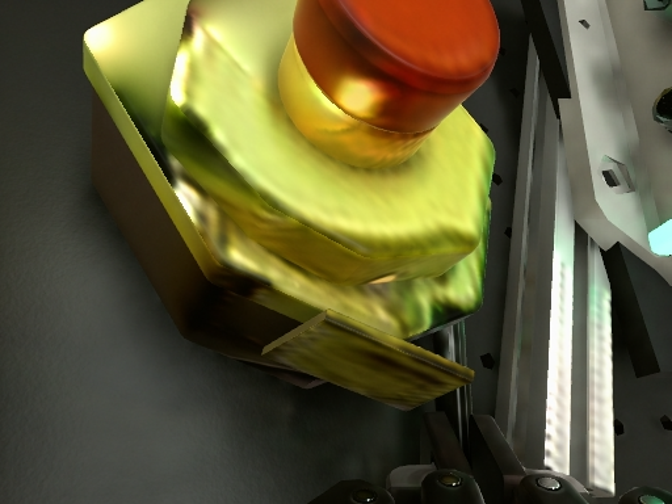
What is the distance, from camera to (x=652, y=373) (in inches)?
6.88

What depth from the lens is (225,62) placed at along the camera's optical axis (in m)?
0.120

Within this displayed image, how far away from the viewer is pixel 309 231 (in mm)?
112

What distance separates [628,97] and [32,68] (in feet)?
0.720

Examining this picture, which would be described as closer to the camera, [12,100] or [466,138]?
[466,138]

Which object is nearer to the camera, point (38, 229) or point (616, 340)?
point (38, 229)

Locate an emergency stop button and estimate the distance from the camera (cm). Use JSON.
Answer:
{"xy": [345, 235], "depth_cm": 11.3}

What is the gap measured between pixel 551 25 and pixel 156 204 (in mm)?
183

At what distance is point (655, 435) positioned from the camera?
0.682ft

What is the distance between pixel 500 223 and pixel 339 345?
0.126 metres

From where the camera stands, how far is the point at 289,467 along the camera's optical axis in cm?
16.7

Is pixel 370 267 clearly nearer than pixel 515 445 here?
Yes

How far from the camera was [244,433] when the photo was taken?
0.166 metres

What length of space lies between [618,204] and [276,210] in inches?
5.40

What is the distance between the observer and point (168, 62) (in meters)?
0.134

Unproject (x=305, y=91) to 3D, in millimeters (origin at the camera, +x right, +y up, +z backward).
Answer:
(-6, 32, -112)

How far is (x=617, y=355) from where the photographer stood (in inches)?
8.57

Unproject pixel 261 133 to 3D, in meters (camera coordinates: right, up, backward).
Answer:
(-0.015, 0.024, -0.115)
